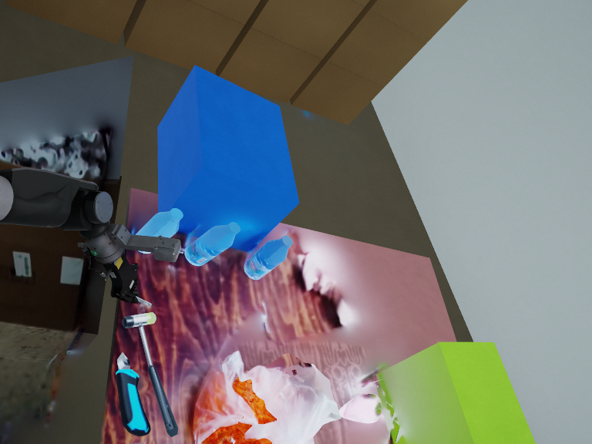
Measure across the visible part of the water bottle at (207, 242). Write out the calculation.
Physical size ≈ 6.0 cm
Opposite edges: (202, 235), (217, 255)
Size in the image = √((217 − 202)² + (255 − 235)²) = 25 px
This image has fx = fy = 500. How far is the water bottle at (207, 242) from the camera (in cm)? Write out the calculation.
Depth = focal length × physical size ÷ size in the image = 500 × 6.0 ÷ 25 = 120.0 cm
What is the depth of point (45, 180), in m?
0.82
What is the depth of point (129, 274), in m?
1.06
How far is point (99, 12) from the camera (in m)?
2.48
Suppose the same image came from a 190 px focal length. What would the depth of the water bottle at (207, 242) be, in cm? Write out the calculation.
Depth = focal length × physical size ÷ size in the image = 190 × 6.0 ÷ 25 = 45.6 cm
